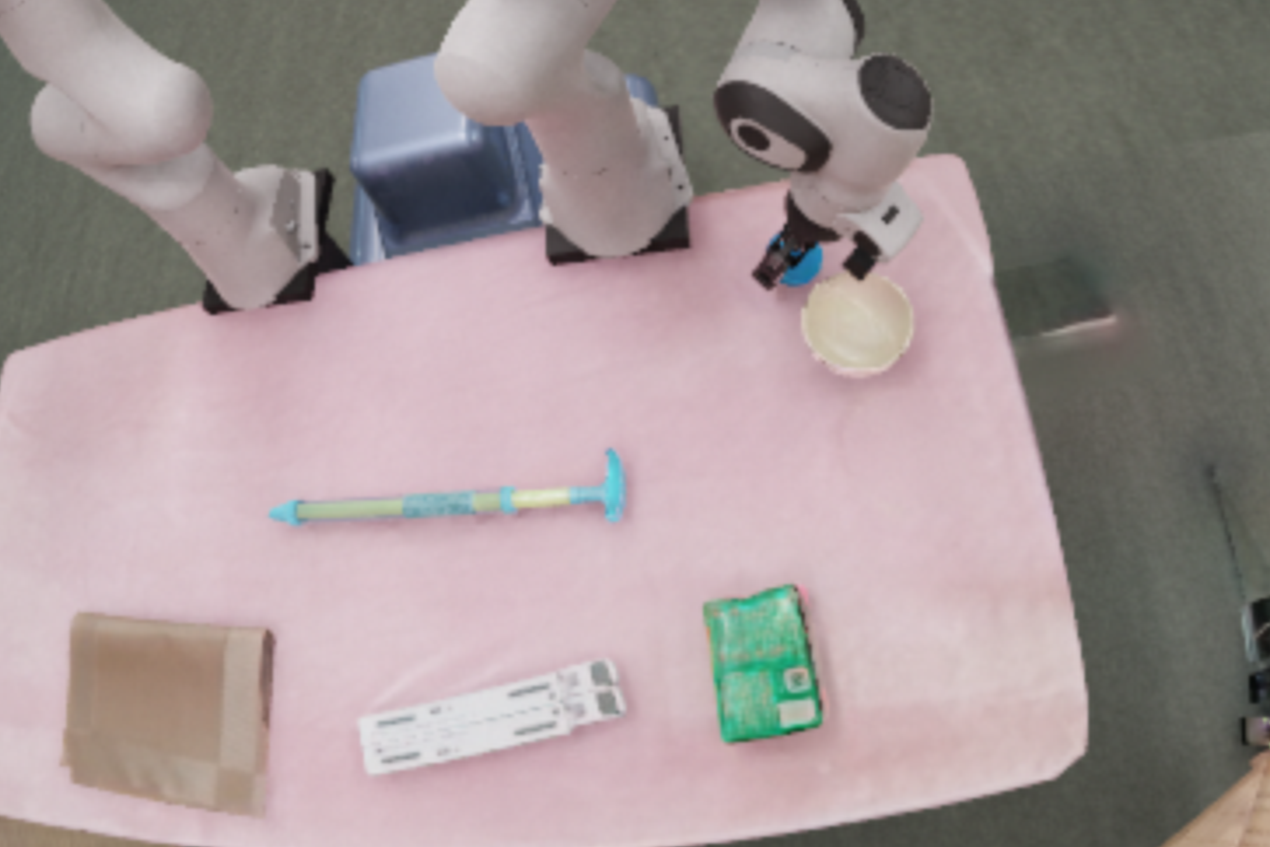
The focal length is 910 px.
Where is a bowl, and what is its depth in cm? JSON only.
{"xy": [837, 334], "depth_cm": 96.4}
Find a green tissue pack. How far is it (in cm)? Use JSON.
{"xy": [778, 645], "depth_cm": 78.7}
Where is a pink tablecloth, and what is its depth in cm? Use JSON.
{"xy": [197, 428], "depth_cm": 111.1}
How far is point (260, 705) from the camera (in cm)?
90.0
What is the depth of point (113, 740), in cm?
92.1
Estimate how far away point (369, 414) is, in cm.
106.1
